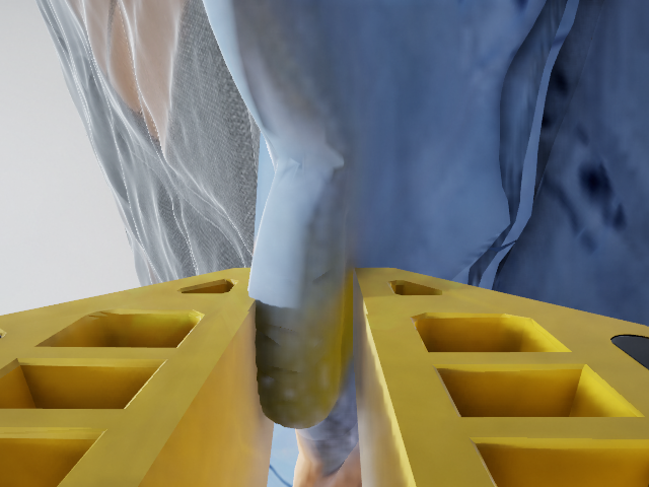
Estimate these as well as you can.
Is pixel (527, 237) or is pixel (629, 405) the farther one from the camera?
Pixel (527, 237).
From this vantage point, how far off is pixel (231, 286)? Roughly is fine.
7 centimetres.
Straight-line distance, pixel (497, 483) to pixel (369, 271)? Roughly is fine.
4 centimetres.
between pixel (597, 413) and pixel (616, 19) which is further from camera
Pixel (616, 19).
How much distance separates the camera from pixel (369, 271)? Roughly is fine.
7 centimetres.
